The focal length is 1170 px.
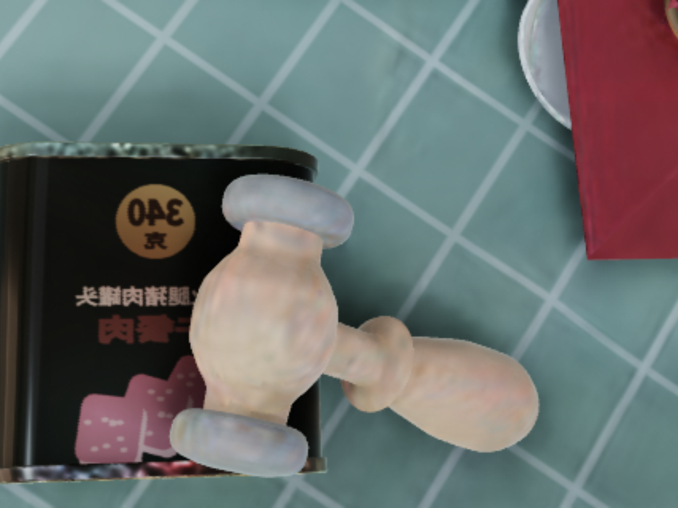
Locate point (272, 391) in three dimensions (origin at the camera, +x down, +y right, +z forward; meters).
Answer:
(0.034, -0.017, 0.292)

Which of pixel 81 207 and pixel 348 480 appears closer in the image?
pixel 81 207

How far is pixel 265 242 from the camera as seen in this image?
0.985 ft

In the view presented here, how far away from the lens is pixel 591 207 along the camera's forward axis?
385mm

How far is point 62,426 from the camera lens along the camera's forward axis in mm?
311

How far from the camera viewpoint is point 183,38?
15.41 inches

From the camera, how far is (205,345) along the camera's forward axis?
0.293 m

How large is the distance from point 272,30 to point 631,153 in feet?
0.419

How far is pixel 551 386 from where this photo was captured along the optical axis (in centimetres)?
38.8

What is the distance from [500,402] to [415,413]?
0.028 m

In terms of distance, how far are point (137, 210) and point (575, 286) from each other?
0.154 m

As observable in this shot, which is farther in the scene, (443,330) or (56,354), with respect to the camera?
(443,330)

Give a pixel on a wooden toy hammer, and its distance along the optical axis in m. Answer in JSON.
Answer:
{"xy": [281, 308], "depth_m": 0.289}

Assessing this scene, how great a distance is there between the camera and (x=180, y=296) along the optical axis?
323 millimetres

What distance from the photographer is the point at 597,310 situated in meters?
0.396

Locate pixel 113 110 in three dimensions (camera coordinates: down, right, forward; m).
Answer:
(-0.047, -0.073, 0.383)

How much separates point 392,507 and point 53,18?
19.3 cm
